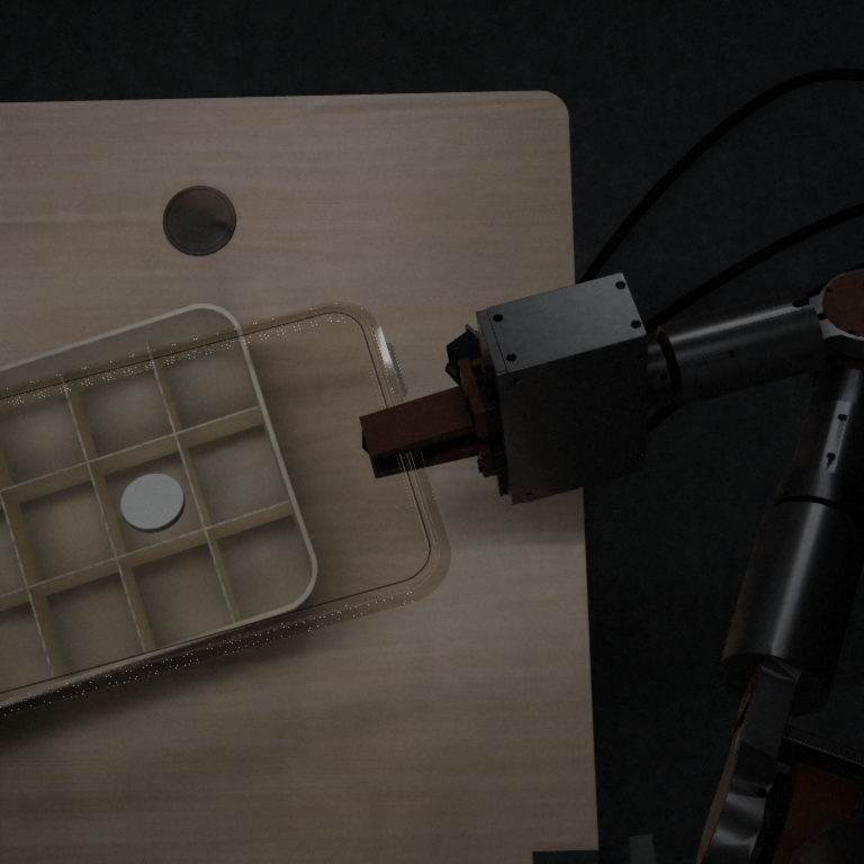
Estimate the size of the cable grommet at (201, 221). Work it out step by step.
Physical size ~ 4.9 cm
Opposite edges: (163, 221), (235, 221)
Size in pixels = 235 - 163 = 72 px
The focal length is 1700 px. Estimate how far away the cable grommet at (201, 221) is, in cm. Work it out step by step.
Depth = focal length * physical size / size in pixels = 1700 * 4.9 / 72 = 115.7 cm
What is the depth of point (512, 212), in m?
1.153
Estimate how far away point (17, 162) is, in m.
1.160
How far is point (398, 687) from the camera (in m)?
1.091
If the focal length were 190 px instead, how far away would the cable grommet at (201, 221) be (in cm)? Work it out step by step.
Depth = focal length * physical size / size in pixels = 190 * 4.9 / 72 = 12.9 cm
